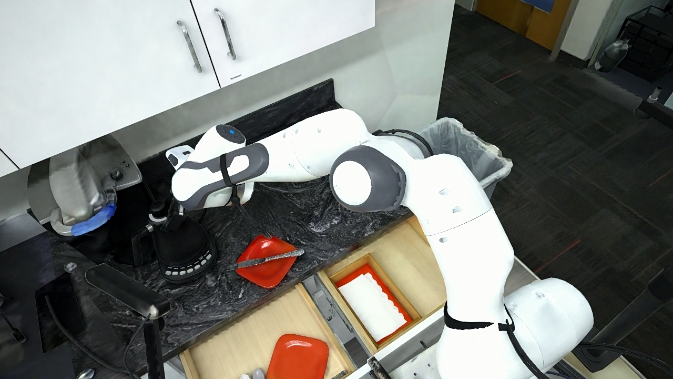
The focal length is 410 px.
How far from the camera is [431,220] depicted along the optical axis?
0.60 m

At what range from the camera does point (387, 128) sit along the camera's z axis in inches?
77.70

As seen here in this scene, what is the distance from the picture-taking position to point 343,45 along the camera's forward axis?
1500 millimetres

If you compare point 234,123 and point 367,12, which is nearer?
point 367,12

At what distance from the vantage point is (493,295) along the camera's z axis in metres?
0.57

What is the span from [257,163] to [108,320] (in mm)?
724

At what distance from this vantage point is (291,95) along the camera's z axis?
1519 mm

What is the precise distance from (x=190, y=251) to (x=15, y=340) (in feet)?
1.65

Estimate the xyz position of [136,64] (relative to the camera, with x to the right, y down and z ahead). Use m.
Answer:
(-0.411, -0.256, 0.836)

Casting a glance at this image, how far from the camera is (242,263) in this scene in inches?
45.99

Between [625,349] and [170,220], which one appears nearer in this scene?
[625,349]

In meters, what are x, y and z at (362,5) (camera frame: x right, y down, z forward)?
(0.065, -0.471, 1.045)

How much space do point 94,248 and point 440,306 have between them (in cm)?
98.4

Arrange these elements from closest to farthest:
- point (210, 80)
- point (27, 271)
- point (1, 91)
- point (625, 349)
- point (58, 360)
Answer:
point (625, 349) → point (1, 91) → point (210, 80) → point (58, 360) → point (27, 271)

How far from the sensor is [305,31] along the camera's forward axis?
100.3 centimetres

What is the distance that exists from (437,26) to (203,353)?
150.5cm

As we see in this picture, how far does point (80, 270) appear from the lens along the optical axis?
121.1 cm
